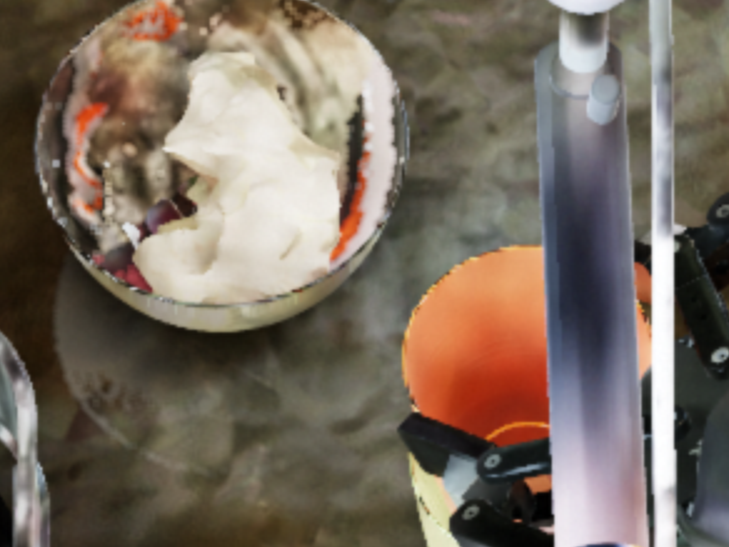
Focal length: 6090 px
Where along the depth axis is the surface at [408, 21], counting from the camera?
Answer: 6.8 feet
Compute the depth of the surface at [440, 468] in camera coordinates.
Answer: 6.0 feet
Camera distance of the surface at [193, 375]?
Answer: 6.6 feet
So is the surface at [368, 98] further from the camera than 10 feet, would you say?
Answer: no
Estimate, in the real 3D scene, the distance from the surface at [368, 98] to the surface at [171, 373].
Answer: 0.4 feet
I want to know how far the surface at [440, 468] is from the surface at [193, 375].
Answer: 0.7 feet
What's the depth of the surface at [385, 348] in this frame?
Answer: 6.6 feet
